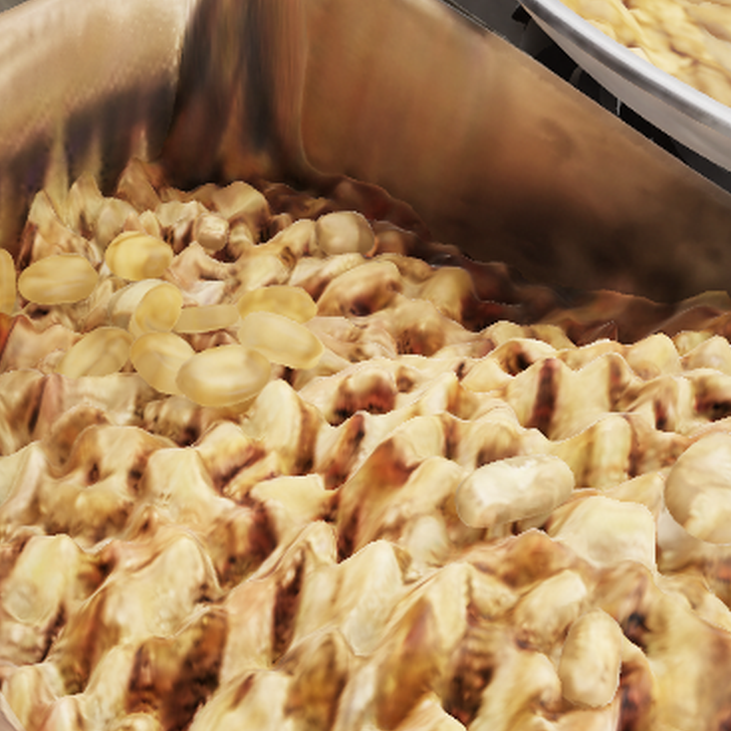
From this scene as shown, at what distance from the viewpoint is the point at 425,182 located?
1.534 ft

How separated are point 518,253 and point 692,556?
197 millimetres

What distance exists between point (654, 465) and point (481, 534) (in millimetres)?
60

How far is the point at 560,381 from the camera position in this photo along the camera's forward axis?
0.330 meters

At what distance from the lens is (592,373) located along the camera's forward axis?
328mm

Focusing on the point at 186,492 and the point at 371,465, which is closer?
the point at 371,465

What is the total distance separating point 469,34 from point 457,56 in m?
0.012

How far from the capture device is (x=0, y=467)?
385 mm

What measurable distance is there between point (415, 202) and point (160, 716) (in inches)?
10.39

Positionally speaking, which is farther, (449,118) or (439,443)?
(449,118)

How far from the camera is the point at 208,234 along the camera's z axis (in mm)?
463

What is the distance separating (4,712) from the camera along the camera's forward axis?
1.015 feet

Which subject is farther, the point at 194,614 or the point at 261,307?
the point at 261,307

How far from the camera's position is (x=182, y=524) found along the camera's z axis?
338 millimetres

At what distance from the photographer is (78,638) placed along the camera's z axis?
0.327 m

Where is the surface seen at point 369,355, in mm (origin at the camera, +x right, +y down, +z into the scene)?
(1, -4, 397)

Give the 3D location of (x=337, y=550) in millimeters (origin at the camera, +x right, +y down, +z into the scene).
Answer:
(-9, 60, 325)
